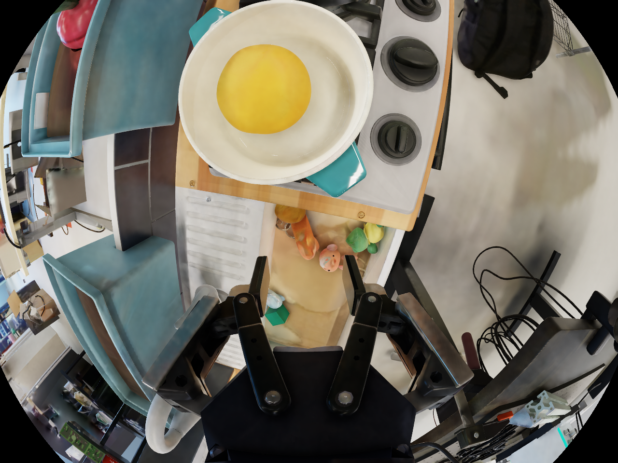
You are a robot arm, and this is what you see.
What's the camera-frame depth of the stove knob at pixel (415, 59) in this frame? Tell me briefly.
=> It's 14.2cm away.
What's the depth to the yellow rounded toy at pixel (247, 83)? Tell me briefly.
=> Its depth is about 10.9cm.
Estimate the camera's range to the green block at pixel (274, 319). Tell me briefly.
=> The green block at pixel (274, 319) sits about 39.8cm away.
